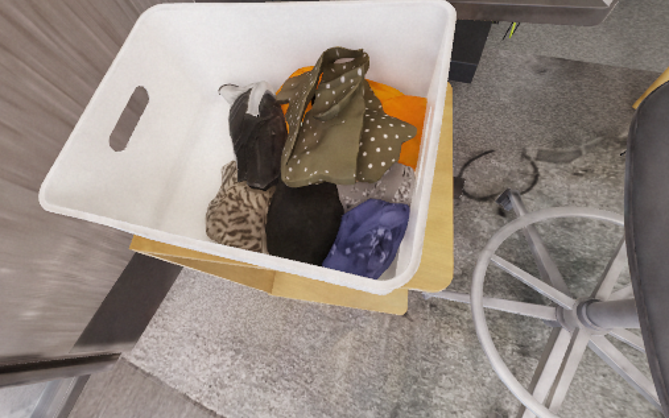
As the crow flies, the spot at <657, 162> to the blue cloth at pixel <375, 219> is 0.294 meters.
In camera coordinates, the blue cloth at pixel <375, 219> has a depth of 0.329 meters.
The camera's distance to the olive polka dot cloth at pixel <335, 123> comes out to 0.324 meters.
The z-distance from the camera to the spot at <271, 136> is 0.398 meters.
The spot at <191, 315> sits 1.063 meters from the camera.
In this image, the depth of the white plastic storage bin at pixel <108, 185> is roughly 0.372 meters.
